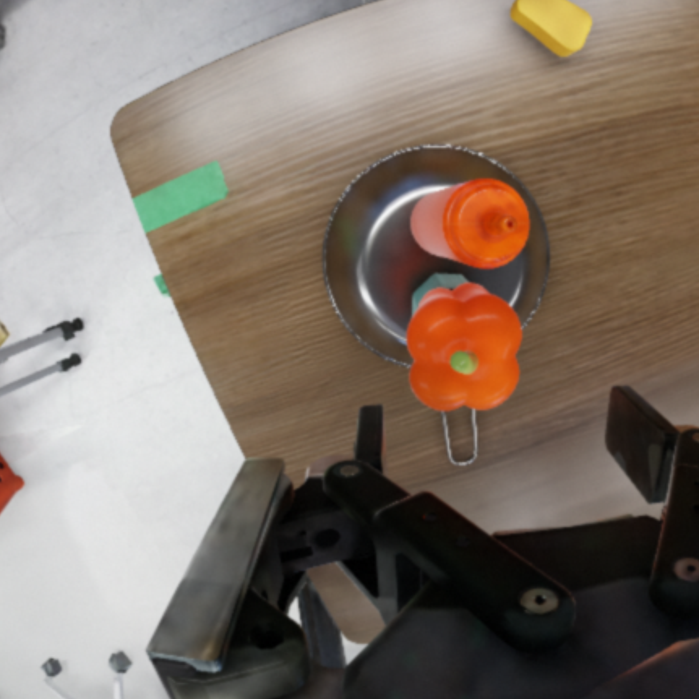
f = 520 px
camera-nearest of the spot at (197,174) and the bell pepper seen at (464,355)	the bell pepper seen at (464,355)
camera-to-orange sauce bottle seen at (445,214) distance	0.185 m
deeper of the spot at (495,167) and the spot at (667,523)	the spot at (495,167)
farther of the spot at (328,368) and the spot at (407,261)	the spot at (328,368)
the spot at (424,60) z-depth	0.263 m
